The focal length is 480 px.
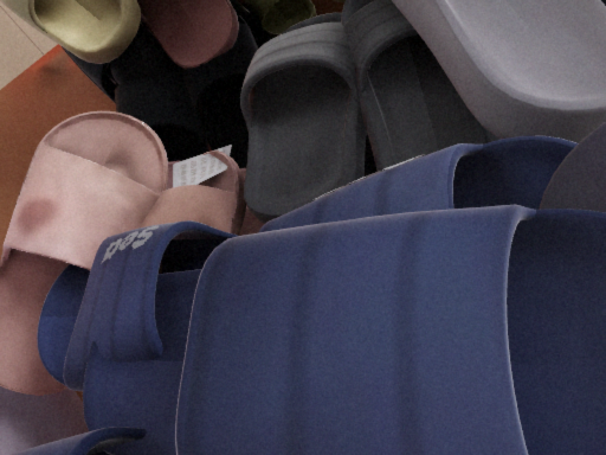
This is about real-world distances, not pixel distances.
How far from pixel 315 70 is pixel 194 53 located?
0.150 meters

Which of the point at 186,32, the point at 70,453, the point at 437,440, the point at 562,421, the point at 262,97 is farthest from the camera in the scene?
the point at 186,32

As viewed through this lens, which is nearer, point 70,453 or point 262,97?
point 70,453

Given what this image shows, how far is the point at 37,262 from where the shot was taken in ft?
1.283

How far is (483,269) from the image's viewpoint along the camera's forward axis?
14.7cm

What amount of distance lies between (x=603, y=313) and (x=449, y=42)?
190 millimetres

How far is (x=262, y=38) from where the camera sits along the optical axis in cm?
59.1

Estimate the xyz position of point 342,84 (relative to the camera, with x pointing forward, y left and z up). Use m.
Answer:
(0.412, -0.034, 0.123)

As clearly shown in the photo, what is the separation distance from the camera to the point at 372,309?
0.145m

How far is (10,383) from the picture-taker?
38.7cm

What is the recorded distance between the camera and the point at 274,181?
1.249 feet

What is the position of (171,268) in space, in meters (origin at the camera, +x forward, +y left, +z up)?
(0.348, 0.096, -0.030)

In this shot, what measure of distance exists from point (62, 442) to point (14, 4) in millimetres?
435

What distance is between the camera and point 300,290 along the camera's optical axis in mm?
152

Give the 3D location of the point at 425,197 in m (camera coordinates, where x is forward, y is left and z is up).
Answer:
(0.216, -0.056, 0.014)

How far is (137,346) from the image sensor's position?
0.260 m

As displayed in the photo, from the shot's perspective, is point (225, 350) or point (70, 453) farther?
point (70, 453)

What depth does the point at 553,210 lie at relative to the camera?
0.570 ft

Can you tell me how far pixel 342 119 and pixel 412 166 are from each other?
0.553 ft

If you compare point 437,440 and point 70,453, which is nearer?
point 437,440

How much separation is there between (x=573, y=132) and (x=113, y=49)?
17.03 inches

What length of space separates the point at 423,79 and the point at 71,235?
11.65 inches

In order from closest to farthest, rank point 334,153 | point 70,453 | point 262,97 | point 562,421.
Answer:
point 562,421 < point 70,453 < point 334,153 < point 262,97
